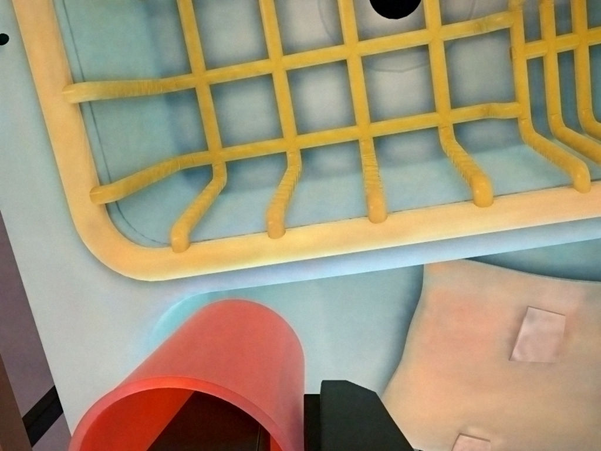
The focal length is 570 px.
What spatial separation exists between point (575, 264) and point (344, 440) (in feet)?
0.463

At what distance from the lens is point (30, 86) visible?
0.144 meters

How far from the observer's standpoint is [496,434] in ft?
0.650

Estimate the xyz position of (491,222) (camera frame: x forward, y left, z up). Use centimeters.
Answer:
(13.4, -4.5, 0.1)

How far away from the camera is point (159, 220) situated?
0.547ft

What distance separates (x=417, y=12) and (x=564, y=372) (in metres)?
0.128

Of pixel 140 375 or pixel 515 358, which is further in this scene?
pixel 515 358

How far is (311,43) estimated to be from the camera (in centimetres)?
18.5

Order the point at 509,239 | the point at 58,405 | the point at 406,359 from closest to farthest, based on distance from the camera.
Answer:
the point at 509,239, the point at 406,359, the point at 58,405

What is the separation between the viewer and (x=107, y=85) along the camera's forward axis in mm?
146

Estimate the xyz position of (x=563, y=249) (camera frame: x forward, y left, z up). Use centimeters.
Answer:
(19.9, -9.1, -0.8)

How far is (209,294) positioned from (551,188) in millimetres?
122

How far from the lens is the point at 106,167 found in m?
0.152

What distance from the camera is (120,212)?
15.5 cm

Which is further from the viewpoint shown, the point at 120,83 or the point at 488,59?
the point at 488,59

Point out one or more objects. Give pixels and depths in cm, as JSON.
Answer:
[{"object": "yellow dish rack", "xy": [76, 143], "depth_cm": 14.0}]

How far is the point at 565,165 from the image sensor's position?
0.445 ft

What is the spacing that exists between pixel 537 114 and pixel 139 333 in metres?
0.140
